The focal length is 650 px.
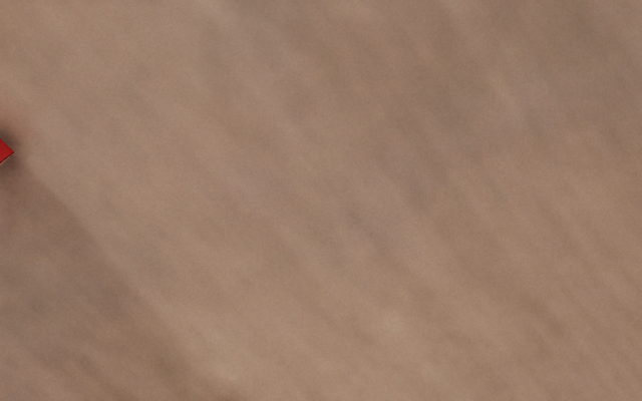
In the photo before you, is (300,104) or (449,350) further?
(449,350)

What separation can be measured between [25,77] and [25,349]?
0.095 m

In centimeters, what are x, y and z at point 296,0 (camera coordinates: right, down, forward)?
(-0.5, -4.4, 14.2)

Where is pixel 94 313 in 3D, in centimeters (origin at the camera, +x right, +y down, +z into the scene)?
(-6.9, 3.4, 19.7)

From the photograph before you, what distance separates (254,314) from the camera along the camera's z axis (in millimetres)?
187

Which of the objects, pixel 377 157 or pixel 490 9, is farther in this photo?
pixel 377 157

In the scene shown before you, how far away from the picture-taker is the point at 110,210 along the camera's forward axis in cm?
17.7

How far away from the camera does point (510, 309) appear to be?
0.173 meters

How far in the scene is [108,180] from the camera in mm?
173

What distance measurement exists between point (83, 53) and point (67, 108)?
0.053 feet

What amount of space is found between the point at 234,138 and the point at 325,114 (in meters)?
0.024

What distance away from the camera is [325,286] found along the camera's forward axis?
0.179 metres

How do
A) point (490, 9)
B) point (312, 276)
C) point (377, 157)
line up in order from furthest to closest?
1. point (312, 276)
2. point (377, 157)
3. point (490, 9)

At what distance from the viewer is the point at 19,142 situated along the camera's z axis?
0.171m

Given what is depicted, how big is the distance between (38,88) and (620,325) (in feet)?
0.530

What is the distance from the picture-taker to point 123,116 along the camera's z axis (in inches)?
6.40

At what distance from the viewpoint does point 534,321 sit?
174 mm

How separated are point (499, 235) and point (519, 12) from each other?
2.17 inches

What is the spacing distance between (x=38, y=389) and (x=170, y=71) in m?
0.128

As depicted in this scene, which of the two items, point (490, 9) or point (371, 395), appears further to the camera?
point (371, 395)

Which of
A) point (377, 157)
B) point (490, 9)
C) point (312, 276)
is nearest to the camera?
point (490, 9)

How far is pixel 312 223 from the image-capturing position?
6.67 inches

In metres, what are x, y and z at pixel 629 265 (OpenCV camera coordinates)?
(0.077, 0.016, 0.161)
